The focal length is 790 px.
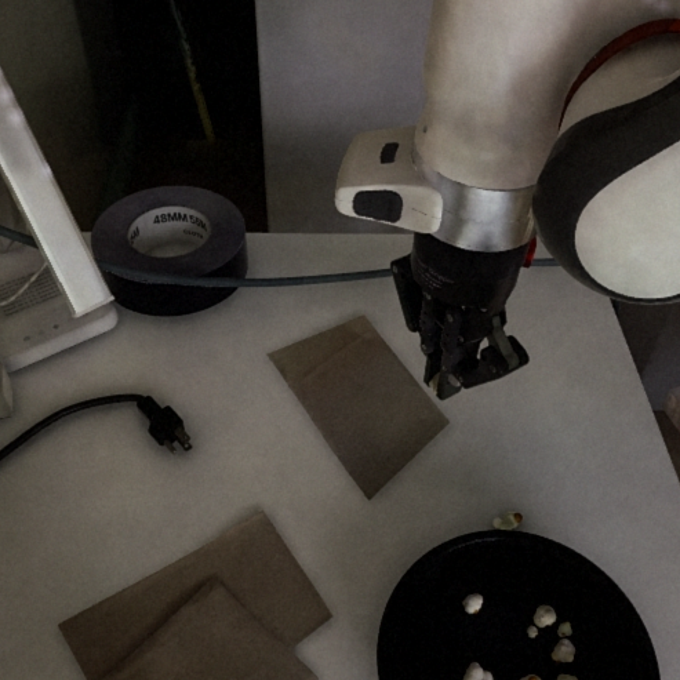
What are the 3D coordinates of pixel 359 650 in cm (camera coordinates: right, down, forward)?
(1.4, 22.0, 56.8)

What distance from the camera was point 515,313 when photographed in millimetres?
798

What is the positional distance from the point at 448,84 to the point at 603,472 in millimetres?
401

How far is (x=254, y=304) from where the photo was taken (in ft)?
2.628

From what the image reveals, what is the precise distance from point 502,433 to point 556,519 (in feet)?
0.297

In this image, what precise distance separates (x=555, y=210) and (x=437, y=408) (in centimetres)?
39.0

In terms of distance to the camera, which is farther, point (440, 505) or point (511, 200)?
point (440, 505)

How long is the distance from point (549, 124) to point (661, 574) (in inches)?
15.04

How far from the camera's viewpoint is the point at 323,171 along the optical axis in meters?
1.523

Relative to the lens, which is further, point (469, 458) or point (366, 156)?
point (469, 458)

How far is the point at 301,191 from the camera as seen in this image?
5.105 feet

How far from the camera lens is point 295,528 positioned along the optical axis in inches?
24.89

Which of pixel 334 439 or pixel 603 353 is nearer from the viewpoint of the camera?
pixel 334 439

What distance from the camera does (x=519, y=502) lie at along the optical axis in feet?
2.134

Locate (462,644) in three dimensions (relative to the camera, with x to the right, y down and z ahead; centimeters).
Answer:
(8.8, 21.7, 56.7)

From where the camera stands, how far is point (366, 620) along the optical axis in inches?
22.96

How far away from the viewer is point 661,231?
1.035ft

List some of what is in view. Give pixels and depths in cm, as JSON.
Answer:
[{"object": "black power cord", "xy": [171, 426], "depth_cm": 66.8}, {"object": "white desk lamp", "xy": [46, 331], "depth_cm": 75.4}, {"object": "brown napkin", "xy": [248, 557], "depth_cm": 61.1}, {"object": "blue-grey cord", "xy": [106, 264], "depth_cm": 70.0}, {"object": "brown square", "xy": [355, 374], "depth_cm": 73.7}]
